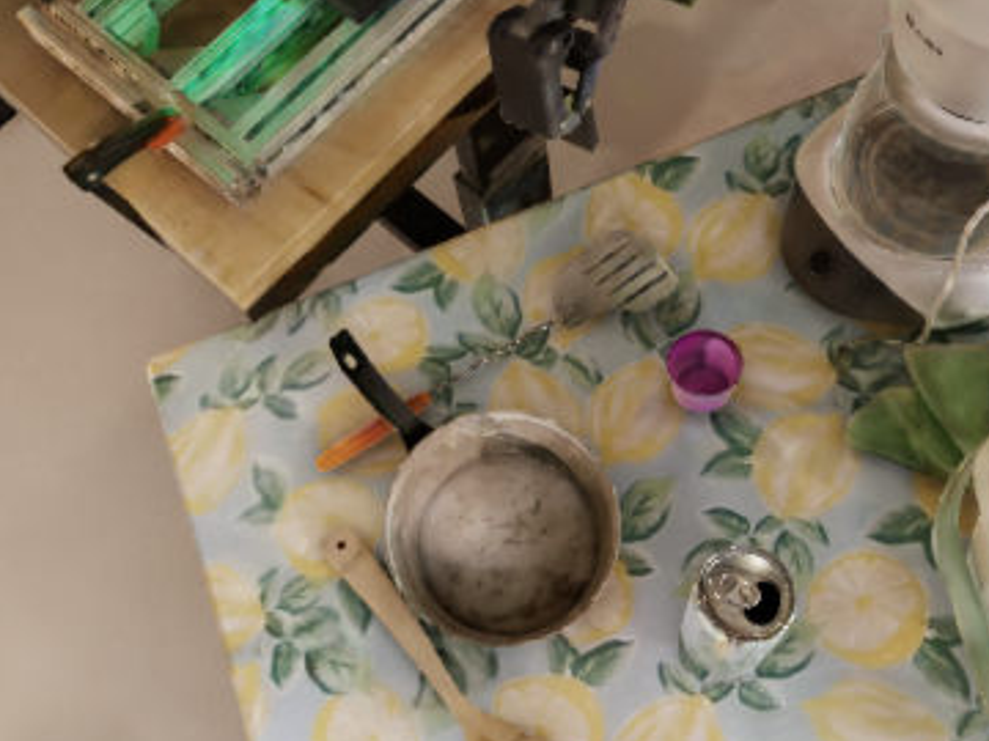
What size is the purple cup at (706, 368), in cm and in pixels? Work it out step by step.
Actual size: about 5.8 cm
Opposite edges: (706, 329), (706, 410)
Size in the image = 410 - 329 = 81 px
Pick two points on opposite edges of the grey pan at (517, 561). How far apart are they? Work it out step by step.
Actual size: about 14.5 cm
Opposite edges: (384, 500), (587, 446)
Size in the image = sqrt((587 - 384)^2 + (500 - 446)^2) = 210 px
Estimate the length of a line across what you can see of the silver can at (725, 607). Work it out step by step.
Actual size: about 5.5 cm
Opposite edges: (689, 595), (788, 628)
Size in the image = sqrt((788 - 689)^2 + (628 - 595)^2) = 104 px
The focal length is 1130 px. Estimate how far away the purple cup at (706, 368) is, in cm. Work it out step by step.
Depth = focal length * actual size / size in the image = 1130 * 5.8 / 81 = 80.9 cm
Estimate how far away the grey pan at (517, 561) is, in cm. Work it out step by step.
Depth = focal length * actual size / size in the image = 1130 * 14.5 / 210 = 78.0 cm
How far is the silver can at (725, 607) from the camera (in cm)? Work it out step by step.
Depth = focal length * actual size / size in the image = 1130 * 5.5 / 104 = 59.8 cm
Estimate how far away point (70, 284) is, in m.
1.856
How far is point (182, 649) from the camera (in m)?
1.577
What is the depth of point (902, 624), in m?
0.751
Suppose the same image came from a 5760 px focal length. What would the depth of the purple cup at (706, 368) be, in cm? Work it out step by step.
Depth = focal length * actual size / size in the image = 5760 * 5.8 / 81 = 412.4 cm
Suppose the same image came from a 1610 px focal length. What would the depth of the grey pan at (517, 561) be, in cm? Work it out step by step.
Depth = focal length * actual size / size in the image = 1610 * 14.5 / 210 = 111.2 cm
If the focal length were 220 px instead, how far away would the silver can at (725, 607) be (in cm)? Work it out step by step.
Depth = focal length * actual size / size in the image = 220 * 5.5 / 104 = 11.6 cm
